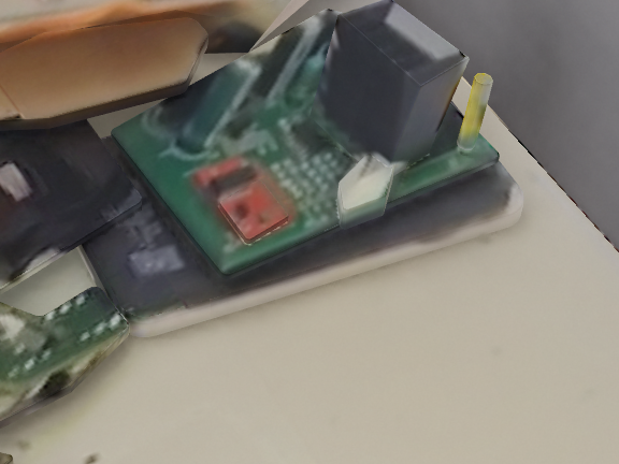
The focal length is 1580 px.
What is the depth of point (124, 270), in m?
0.314
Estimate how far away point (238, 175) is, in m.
0.328
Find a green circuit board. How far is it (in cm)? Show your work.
Location: (332, 117)
Opposite edges: (160, 200), (469, 59)
Span in pixels = √((469 - 160)² + (200 - 59)²) = 340 px
Real span ≈ 6.9 cm
Distance = focal length · real span / span in pixels = 1580 · 6.9 / 340 = 32.1 cm
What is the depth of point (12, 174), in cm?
32.6
